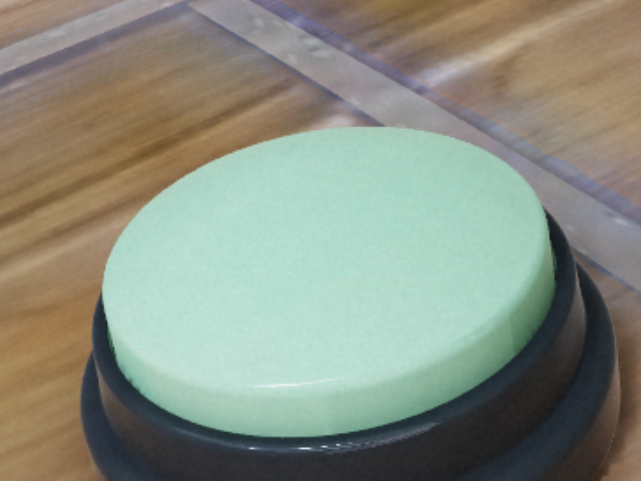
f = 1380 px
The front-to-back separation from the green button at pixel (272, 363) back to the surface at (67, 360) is 66 millimeters.
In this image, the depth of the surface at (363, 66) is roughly 334 millimeters.
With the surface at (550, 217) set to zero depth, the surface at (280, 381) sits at -36 millimeters.
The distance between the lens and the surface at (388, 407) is 190 millimeters.
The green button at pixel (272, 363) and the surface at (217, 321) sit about 11 millimeters from each other.
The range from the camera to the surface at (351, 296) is 193 millimeters.
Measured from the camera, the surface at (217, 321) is 196 millimeters away.
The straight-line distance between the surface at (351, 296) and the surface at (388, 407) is 16 millimeters.
